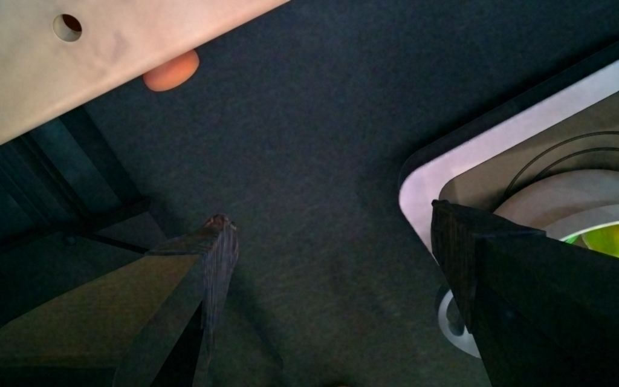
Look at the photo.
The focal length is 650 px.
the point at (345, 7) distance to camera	305 millimeters.
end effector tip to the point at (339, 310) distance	264 millimeters.
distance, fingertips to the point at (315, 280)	246 millimeters.
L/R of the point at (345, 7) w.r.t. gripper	Right.
